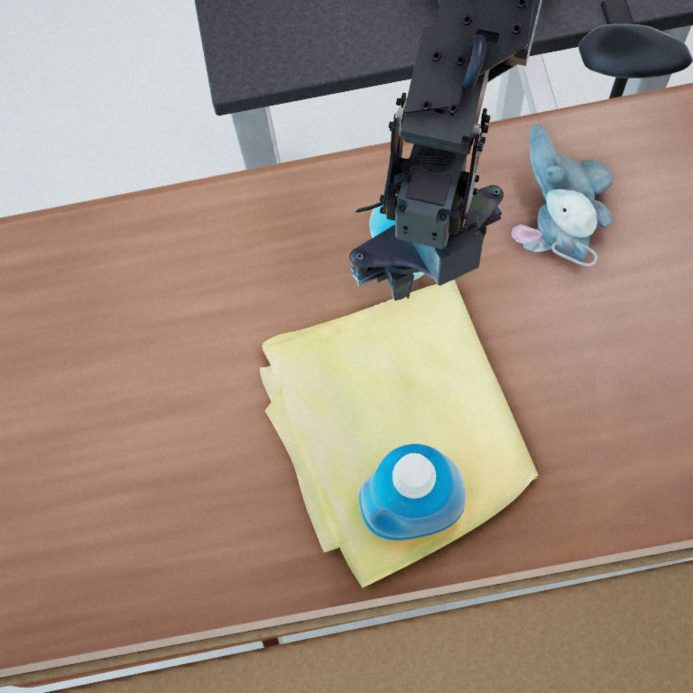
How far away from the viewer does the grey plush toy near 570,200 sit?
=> 804 mm
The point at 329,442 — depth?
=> 780 mm
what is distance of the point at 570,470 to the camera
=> 775 mm
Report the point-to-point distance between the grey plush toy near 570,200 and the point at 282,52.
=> 263 mm
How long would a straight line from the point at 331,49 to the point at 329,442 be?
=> 323 mm
